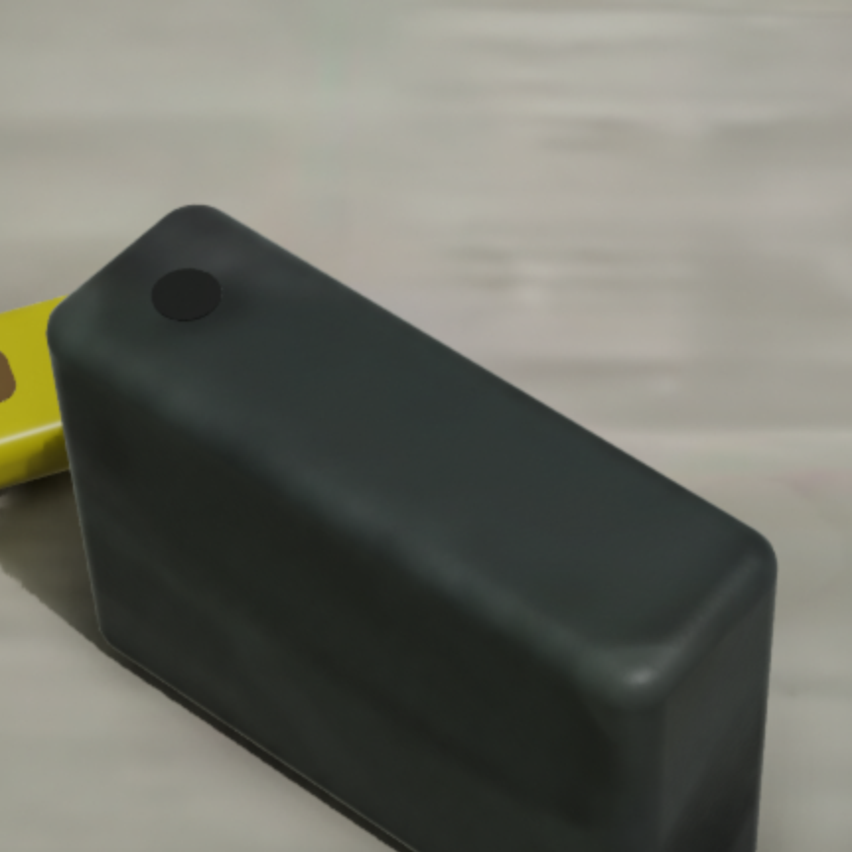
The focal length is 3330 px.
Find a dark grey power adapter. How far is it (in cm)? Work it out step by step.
Position in the image: (521, 756)
Edges: (45, 331), (758, 807)
Span in the image = √((758 - 45)² + (807 - 331)²) = 857 px
Actual span ≈ 9.7 cm
Depth = focal length · actual span / span in the image = 3330 · 9.7 / 857 = 37.7 cm
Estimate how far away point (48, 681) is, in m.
0.418
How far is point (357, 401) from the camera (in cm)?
36.8
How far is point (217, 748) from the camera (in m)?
0.412
